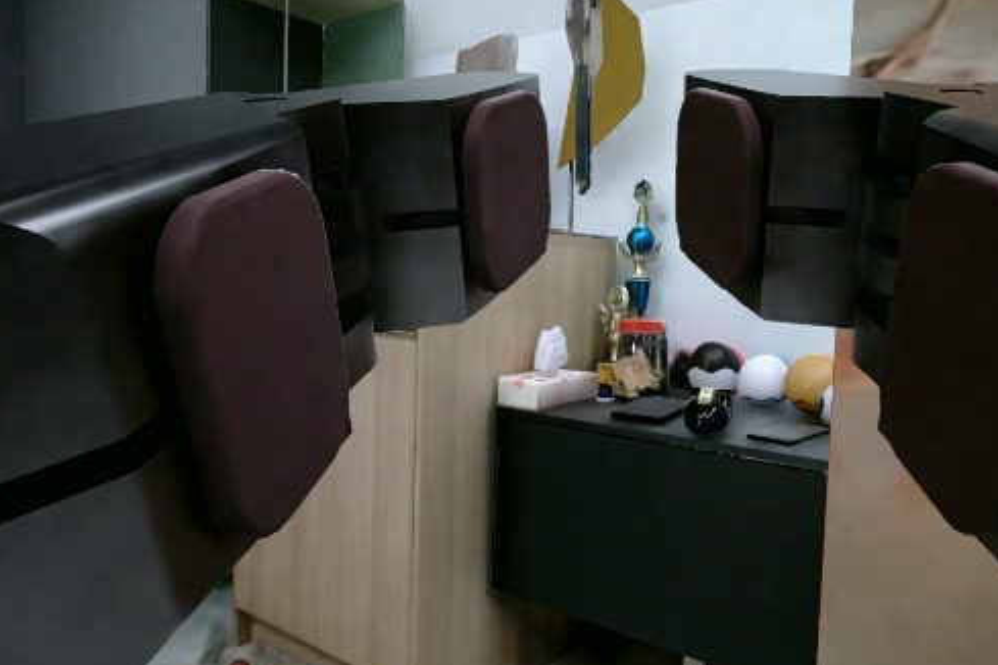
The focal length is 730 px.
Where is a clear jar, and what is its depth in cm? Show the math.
Position in the image: (633, 360)
Opposite edges: (616, 360), (667, 360)
Size in pixels = 667 − 616 = 51 px
Real size ≈ 10.1 cm
Distance from the camera = focal length × real size ÷ size in pixels = 730 × 10.1 ÷ 51 = 144.6 cm
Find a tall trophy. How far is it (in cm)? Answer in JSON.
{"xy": [637, 235], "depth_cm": 163.1}
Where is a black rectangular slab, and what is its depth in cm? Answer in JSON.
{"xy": [664, 415], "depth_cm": 125.3}
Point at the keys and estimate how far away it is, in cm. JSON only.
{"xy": [586, 52], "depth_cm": 15.9}
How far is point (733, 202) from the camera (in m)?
0.109
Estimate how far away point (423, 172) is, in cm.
10.2
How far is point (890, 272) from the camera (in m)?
0.090
